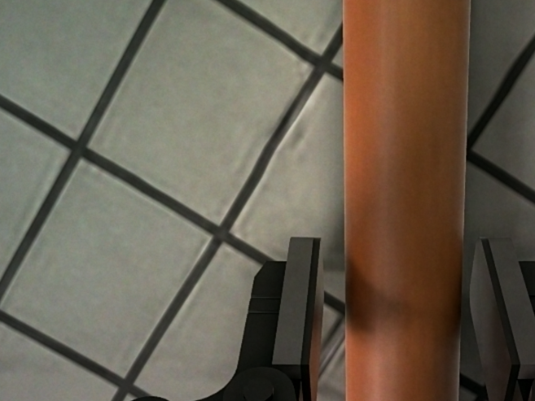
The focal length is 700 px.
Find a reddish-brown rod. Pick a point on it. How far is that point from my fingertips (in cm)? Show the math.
Where the fingertips would meet: at (399, 284), depth ~ 15.5 cm
Reddish-brown rod: at (427, 15), depth ~ 13.1 cm
Forward = object depth - fingertip depth = 13.1 - 15.5 = -2.4 cm
Right of the fingertips ~ 0.4 cm
Down from the fingertips ~ -5.4 cm
Straight-line distance = sqrt(forward**2 + right**2 + down**2) = sqrt((-2.4)**2 + 0.4**2 + (-5.4)**2) = 5.9 cm
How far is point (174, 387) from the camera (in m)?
0.176
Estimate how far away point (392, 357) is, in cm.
14.6
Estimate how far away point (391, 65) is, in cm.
13.3
